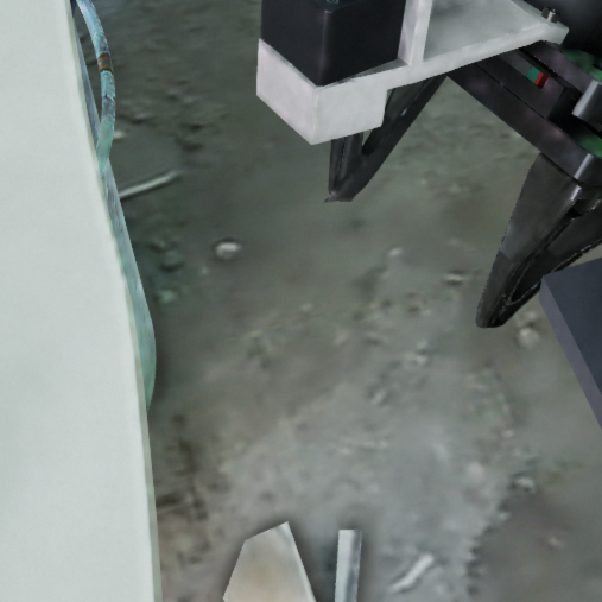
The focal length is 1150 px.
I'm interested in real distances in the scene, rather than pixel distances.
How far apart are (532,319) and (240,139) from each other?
223 millimetres

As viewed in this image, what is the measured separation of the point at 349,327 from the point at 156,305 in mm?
115

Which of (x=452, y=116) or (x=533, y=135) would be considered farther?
(x=452, y=116)

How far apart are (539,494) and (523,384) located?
0.066 m

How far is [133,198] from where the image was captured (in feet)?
2.378

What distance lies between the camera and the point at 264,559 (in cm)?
58.6

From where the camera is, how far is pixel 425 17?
320mm

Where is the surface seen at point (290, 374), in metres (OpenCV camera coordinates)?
(-0.006, 0.042, 0.651)

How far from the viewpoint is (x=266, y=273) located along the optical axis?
0.688 m

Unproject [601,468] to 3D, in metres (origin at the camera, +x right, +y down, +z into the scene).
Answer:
(0.162, 0.090, 0.605)

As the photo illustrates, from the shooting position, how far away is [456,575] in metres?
0.582

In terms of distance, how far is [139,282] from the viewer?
617 mm

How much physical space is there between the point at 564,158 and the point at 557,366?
31.0 centimetres

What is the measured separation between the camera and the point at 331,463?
62.1cm

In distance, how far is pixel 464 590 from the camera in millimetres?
577
